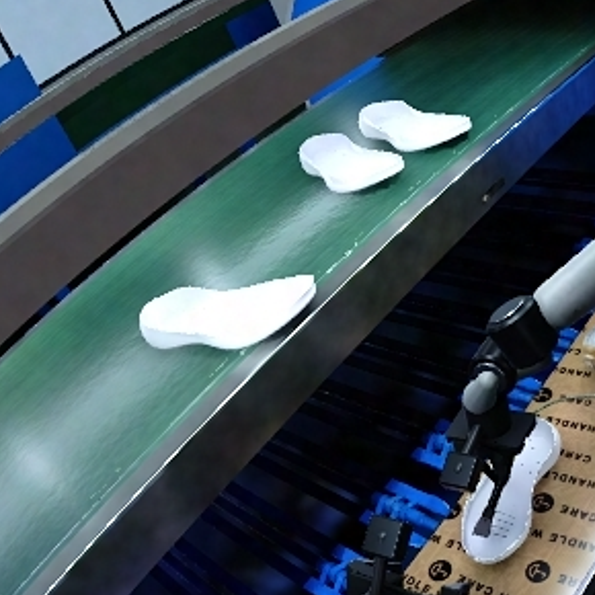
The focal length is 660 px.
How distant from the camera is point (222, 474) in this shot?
0.688m

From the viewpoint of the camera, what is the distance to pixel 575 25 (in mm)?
1257

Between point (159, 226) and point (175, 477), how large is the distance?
0.626 meters

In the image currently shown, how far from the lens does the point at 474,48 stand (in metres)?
1.336

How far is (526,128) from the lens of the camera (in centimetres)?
95.7

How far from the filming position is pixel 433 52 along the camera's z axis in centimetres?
141.2

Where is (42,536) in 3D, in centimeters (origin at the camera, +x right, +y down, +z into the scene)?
(-27.4, 23.8, 63.1)

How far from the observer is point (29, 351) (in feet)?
3.310

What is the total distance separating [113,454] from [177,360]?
14.4 centimetres

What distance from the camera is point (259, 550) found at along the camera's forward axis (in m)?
1.045

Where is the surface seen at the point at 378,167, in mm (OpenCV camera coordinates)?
(116, -193, 965)

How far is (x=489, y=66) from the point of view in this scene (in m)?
1.201

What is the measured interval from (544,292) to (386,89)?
765 mm

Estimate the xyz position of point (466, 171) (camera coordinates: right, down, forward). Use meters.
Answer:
(0.226, -0.176, 0.878)

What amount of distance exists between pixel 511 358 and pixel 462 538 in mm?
299

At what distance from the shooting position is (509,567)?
2.570 feet
